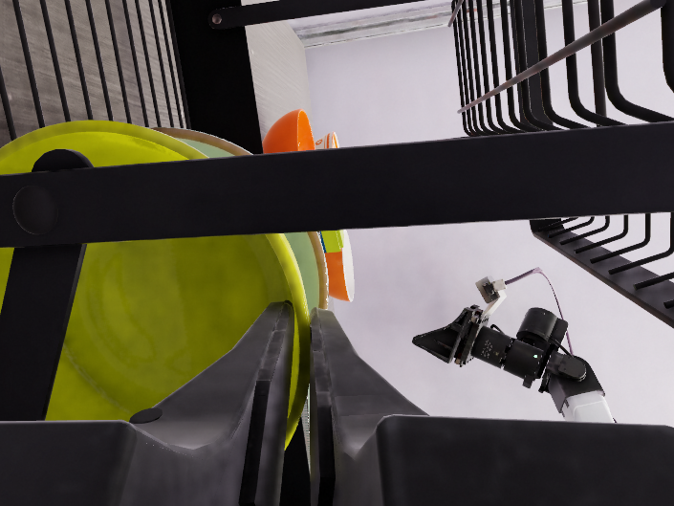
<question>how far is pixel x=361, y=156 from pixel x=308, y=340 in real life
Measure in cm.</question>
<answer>6.8 centimetres</answer>
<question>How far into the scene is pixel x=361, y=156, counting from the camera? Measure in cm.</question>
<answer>7.6 centimetres</answer>
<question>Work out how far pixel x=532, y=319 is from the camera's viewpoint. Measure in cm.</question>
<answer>93.2 centimetres</answer>
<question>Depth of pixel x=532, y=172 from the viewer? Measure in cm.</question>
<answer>7.4 centimetres</answer>
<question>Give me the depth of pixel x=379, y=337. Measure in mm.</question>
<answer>1107 millimetres</answer>
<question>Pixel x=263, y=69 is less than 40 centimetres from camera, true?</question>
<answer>no</answer>
